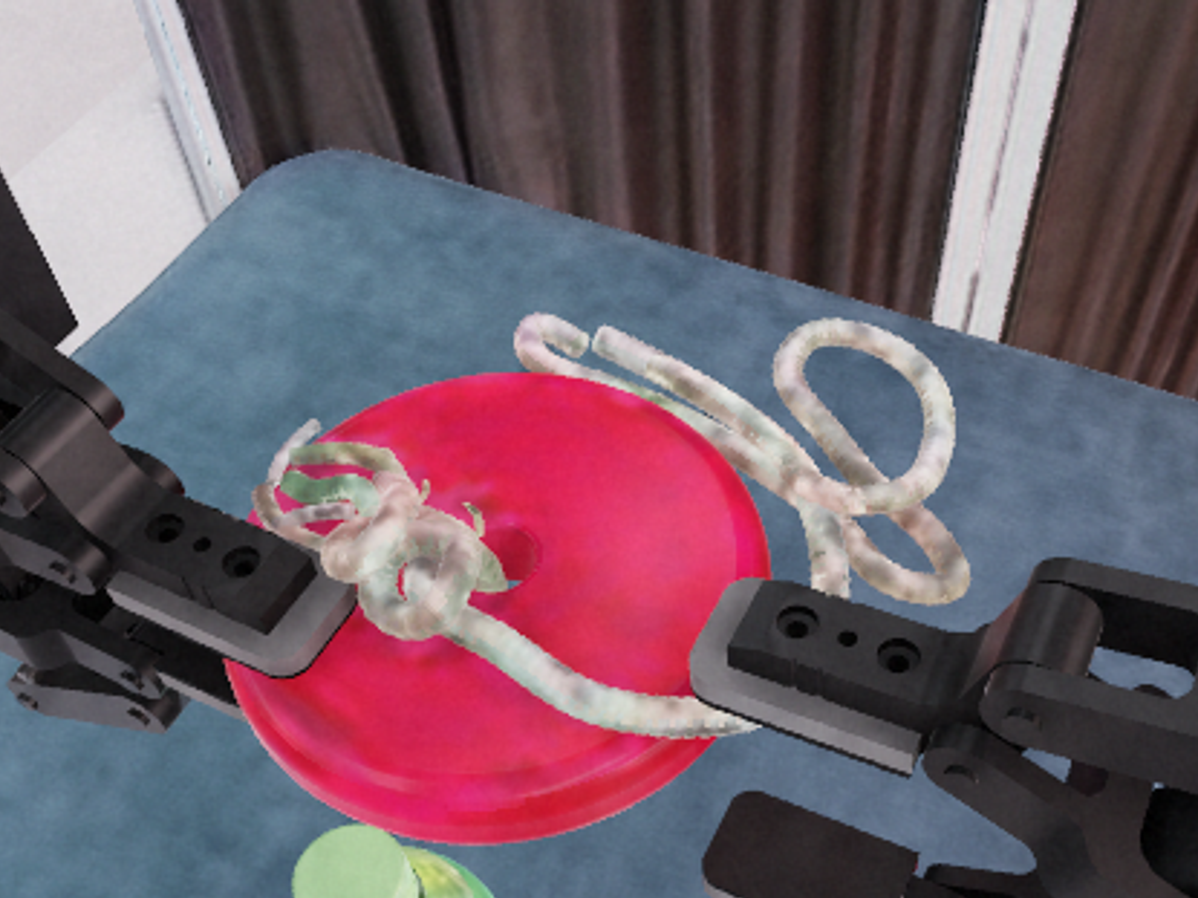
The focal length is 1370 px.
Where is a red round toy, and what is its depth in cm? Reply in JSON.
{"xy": [567, 688], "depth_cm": 22.2}
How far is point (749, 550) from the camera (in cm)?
24.5
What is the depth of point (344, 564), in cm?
23.0
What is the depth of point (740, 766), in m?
0.610
